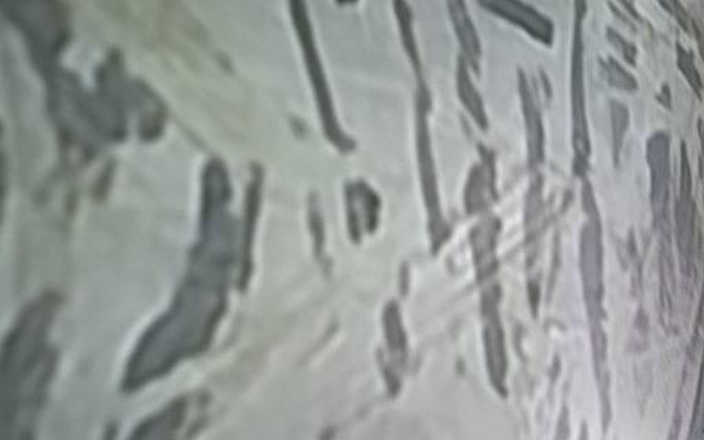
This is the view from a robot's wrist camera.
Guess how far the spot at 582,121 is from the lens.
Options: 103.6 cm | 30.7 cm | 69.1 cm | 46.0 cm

30.7 cm

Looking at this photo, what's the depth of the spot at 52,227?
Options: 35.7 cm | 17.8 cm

17.8 cm

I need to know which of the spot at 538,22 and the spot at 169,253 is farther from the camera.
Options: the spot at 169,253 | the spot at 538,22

the spot at 538,22

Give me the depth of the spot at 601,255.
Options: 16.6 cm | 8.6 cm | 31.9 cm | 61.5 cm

31.9 cm

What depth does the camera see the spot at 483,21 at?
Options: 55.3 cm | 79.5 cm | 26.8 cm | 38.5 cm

26.8 cm

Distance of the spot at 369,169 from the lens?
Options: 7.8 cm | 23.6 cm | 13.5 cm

23.6 cm

